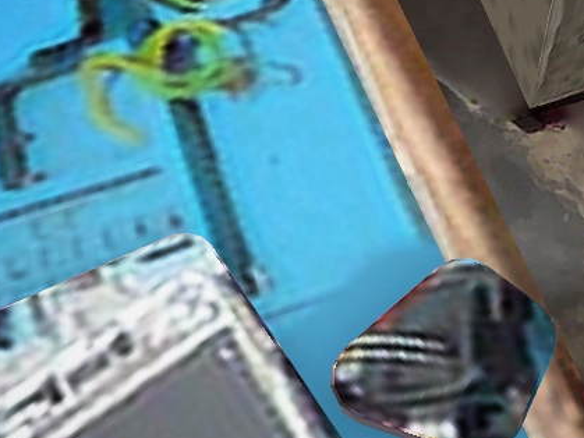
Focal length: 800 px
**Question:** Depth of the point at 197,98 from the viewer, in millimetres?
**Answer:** Somewhere near 200 mm.

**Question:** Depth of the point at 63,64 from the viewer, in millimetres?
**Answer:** Somewhere near 210 mm.

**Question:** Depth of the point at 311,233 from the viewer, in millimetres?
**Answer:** Somewhere near 180 mm.

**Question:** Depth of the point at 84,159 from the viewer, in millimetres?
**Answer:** Somewhere near 197 mm.

